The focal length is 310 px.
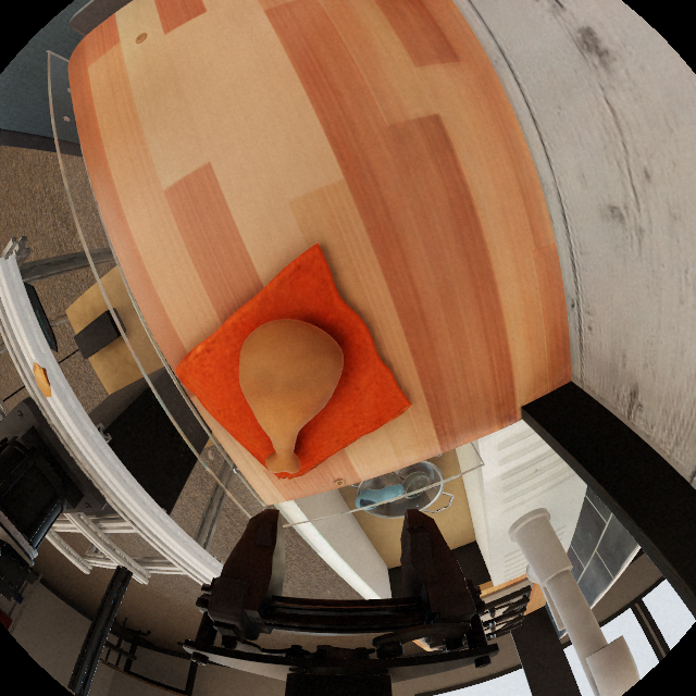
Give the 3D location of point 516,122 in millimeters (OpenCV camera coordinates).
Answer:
(95, -127, 120)

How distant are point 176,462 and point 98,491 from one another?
0.733 ft

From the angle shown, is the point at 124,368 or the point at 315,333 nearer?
the point at 315,333

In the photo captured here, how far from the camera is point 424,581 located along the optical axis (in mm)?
76

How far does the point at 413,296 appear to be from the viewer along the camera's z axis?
156 millimetres

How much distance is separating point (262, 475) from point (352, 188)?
0.190 metres

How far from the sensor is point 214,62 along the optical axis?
103mm

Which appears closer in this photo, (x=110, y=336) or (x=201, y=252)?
(x=201, y=252)

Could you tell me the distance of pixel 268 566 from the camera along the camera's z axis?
8.3 centimetres

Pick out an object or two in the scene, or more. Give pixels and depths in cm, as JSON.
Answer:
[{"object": "tap spout", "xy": [575, 603], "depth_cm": 13.6}, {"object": "chicken drumstick", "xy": [285, 365], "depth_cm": 12.5}]

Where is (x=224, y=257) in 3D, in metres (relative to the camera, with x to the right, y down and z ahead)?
(-0.064, -0.047, 0.144)

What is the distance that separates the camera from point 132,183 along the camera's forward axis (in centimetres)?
12.4

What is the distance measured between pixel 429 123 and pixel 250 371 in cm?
15.1

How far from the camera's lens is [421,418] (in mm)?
184

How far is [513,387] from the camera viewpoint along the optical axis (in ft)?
0.589

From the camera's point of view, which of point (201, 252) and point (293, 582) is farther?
point (293, 582)

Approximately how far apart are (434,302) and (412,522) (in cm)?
10.9

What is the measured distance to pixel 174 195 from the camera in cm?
13.0
